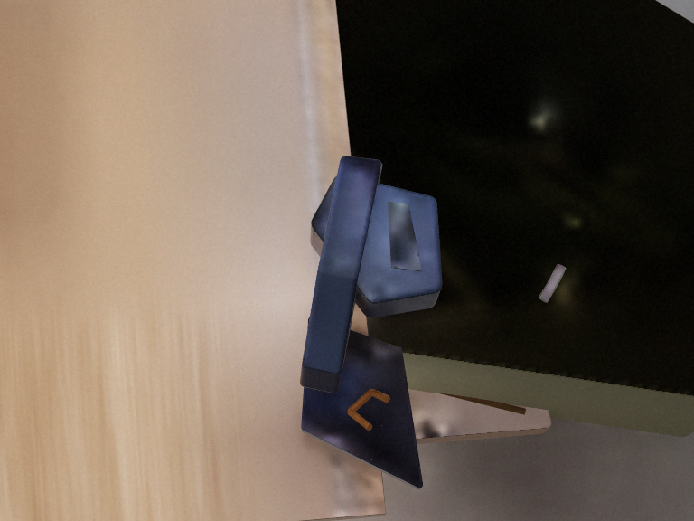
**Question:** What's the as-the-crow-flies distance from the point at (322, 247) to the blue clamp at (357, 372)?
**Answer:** 6.7cm

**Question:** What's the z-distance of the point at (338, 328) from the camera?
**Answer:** 77.8cm

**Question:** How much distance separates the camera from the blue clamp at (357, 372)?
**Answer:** 82.2cm

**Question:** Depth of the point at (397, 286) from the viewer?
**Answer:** 77.0cm

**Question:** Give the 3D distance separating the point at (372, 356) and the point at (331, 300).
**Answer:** 6.1cm

